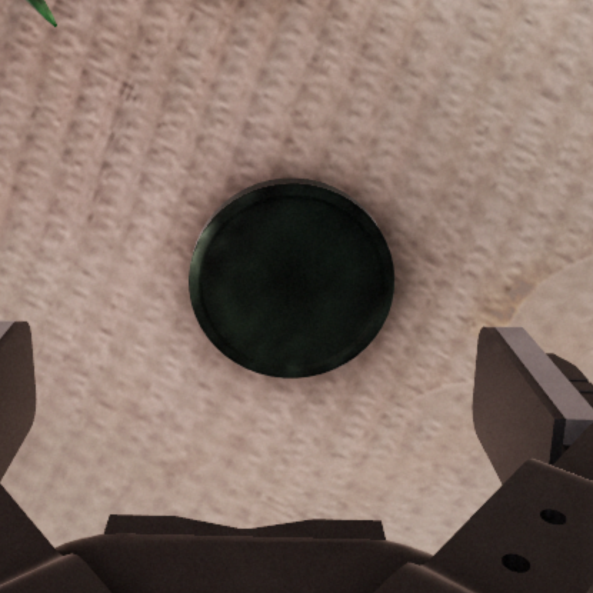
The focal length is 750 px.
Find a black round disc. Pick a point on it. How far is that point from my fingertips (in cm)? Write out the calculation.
Where the fingertips would meet: pixel (251, 356), depth ≈ 15.1 cm
Black round disc: pixel (287, 305), depth ≈ 21.5 cm
Forward = object depth − fingertip depth = 21.5 − 15.1 = 6.4 cm
Right of the fingertips ≈ 1.2 cm
Down from the fingertips ≈ -0.4 cm
Distance = √(forward² + right² + down²) = √(6.4² + 1.2² + (-0.4)²) = 6.5 cm
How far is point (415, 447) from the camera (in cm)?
23.6
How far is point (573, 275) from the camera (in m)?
0.219
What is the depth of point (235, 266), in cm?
21.3
